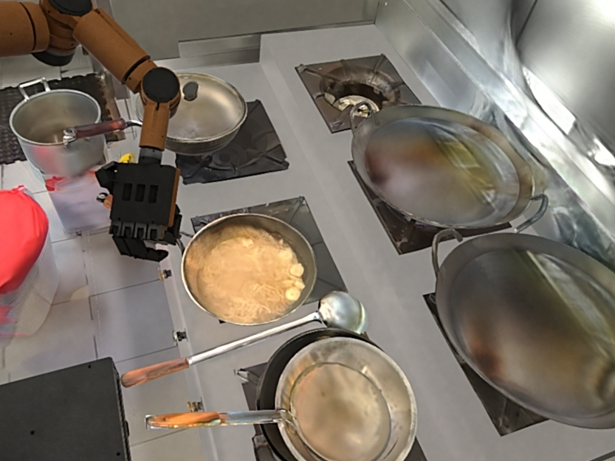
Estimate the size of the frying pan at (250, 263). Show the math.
Real span ~ 28.3 cm
Edge pixels: (183, 282), (314, 256)
Span in pixels = sqrt((314 - 183)**2 + (282 - 256)**2) = 134 px
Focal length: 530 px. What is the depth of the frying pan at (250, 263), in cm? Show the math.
Distance = focal length * real span / span in pixels = 530 * 28.3 / 134 = 111.9 cm
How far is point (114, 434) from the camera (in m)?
1.334
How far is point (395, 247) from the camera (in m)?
1.171
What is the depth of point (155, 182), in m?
1.020
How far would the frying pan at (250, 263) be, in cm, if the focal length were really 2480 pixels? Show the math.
Distance = focal length * real span / span in pixels = 2480 * 28.3 / 134 = 523.8 cm
